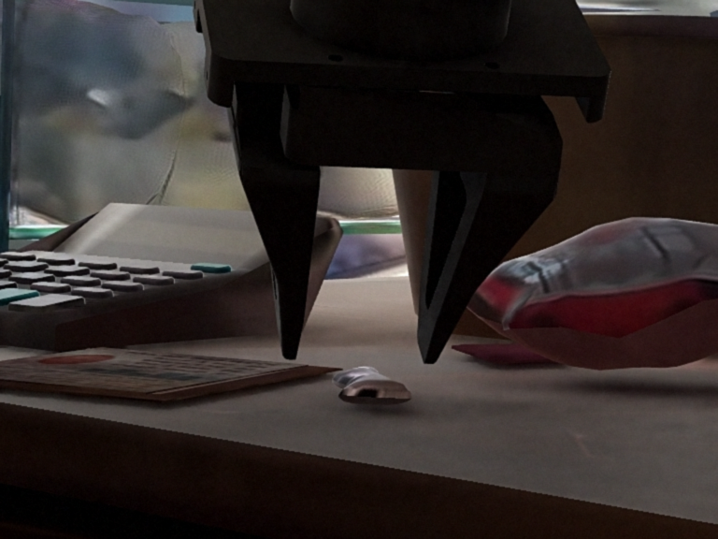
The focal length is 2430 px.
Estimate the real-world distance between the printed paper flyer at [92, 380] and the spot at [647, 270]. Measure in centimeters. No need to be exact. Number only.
16

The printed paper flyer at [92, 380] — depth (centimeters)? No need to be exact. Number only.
67

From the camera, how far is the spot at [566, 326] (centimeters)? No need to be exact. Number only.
70

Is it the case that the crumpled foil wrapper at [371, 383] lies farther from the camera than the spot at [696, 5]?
no

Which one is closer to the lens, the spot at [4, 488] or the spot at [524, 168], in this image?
spot at [524, 168]

